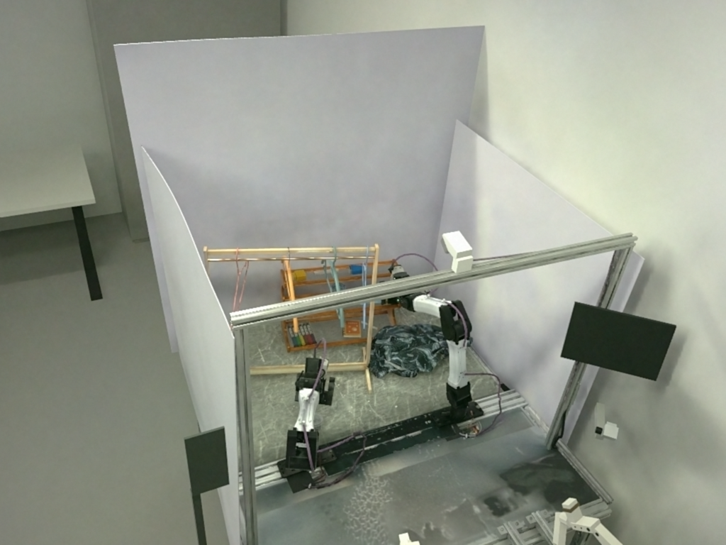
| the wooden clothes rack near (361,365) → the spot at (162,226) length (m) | 0.94 |
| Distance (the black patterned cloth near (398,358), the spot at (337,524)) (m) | 0.75 |
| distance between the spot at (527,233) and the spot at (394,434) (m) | 0.88 |
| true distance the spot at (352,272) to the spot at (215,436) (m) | 1.31 |
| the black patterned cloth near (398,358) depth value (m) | 2.65 |
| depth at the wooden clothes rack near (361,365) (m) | 2.62 |
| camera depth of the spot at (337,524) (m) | 2.09 |
